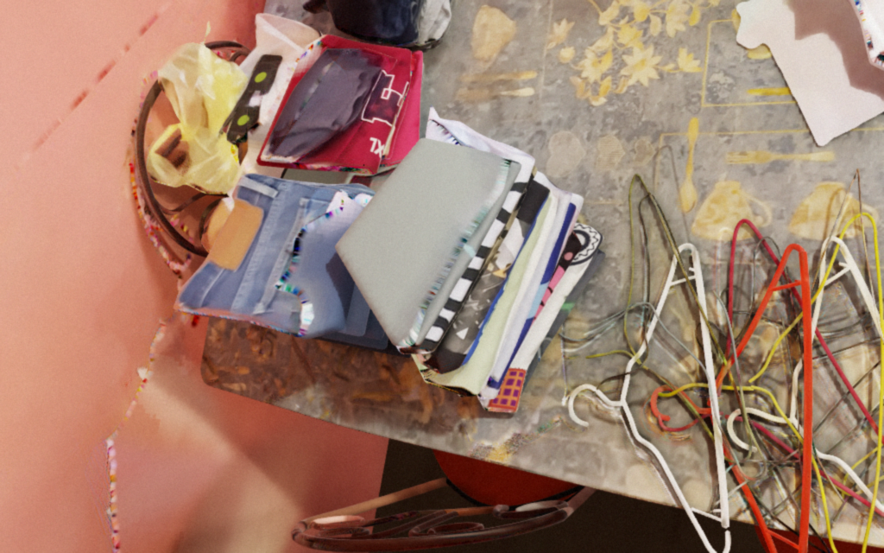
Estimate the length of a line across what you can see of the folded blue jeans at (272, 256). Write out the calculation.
Physical span ≈ 20.2 cm
Endpoints: (257, 325), (289, 181)
Apparent span = √((289 - 257)² + (325 - 181)²) = 148 px
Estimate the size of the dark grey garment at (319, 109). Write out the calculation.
Physical span ≈ 21.3 cm
Endpoints: (280, 162), (365, 48)
Apparent span = √((365 - 280)² + (162 - 48)²) = 142 px
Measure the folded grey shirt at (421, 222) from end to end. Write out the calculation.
Physical span ≈ 21.9 cm
Endpoints: (370, 308), (468, 147)
Apparent span = √((468 - 370)² + (308 - 147)²) = 188 px
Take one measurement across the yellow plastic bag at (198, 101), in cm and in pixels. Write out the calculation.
Physical span ≈ 22.0 cm
Endpoints: (190, 186), (205, 45)
Apparent span = √((205 - 190)² + (186 - 45)²) = 142 px
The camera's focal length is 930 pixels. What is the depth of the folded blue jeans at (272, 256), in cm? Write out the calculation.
Distance from the camera = focal length × physical span / apparent span = 930 × 20.2 / 148 = 126.9 cm
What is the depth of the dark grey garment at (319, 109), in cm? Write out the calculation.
Distance from the camera = focal length × physical span / apparent span = 930 × 21.3 / 142 = 139.5 cm
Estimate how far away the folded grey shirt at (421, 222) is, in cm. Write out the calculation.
Distance from the camera = focal length × physical span / apparent span = 930 × 21.9 / 188 = 108.3 cm
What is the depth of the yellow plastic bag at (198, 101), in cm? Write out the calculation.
Distance from the camera = focal length × physical span / apparent span = 930 × 22.0 / 142 = 144.1 cm
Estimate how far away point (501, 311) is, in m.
1.15
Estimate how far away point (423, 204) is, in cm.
108.7
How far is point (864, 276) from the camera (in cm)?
110.5
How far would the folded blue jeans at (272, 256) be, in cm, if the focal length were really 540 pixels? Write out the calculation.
Distance from the camera = focal length × physical span / apparent span = 540 × 20.2 / 148 = 73.7 cm
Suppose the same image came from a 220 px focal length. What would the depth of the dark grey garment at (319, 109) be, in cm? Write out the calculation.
Distance from the camera = focal length × physical span / apparent span = 220 × 21.3 / 142 = 33.0 cm
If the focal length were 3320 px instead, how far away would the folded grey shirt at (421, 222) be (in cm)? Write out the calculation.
Distance from the camera = focal length × physical span / apparent span = 3320 × 21.9 / 188 = 386.7 cm
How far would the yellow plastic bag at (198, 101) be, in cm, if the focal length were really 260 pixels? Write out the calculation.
Distance from the camera = focal length × physical span / apparent span = 260 × 22.0 / 142 = 40.3 cm
